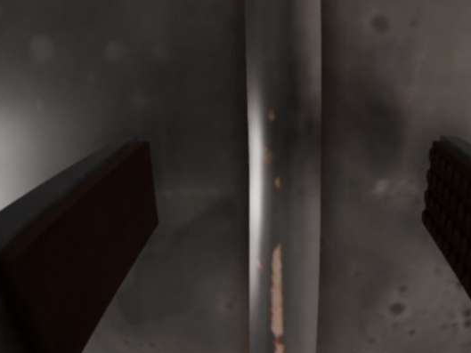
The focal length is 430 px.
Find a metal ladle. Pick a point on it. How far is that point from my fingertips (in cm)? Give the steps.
Where the fingertips would meet: pixel (288, 173), depth ≈ 9.9 cm
Metal ladle: pixel (294, 228), depth ≈ 10.0 cm
Ahead = object depth - fingertip depth = 10.0 - 9.9 = 0.1 cm
Right of the fingertips ≈ 0.1 cm
Down from the fingertips ≈ 1.3 cm
Total distance = √(ahead² + right² + down²) = √(0.1² + 0.1² + 1.3²) = 1.3 cm
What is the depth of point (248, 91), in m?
0.089
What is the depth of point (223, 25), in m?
0.094
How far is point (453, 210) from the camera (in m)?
0.076
